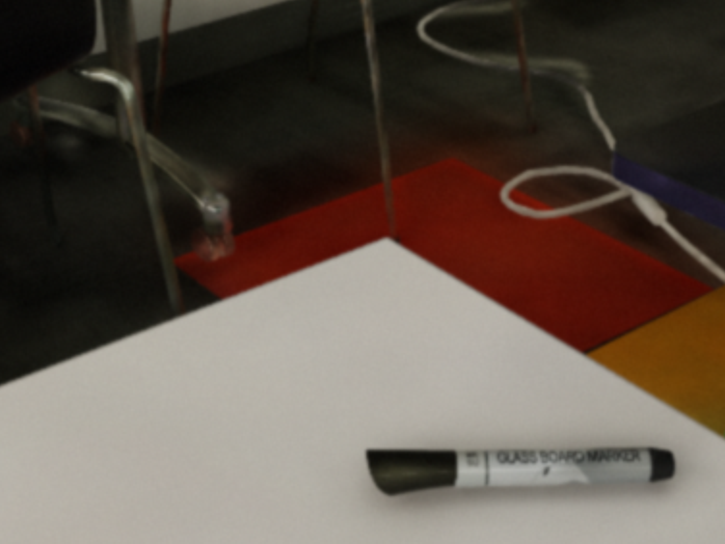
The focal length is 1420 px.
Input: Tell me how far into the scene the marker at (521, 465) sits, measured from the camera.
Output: 625 millimetres
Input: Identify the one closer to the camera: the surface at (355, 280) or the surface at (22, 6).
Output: The surface at (355, 280)
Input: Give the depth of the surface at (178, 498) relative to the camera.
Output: 631 millimetres
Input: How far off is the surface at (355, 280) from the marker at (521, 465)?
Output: 205 millimetres
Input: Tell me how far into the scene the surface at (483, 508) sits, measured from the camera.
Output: 625 millimetres
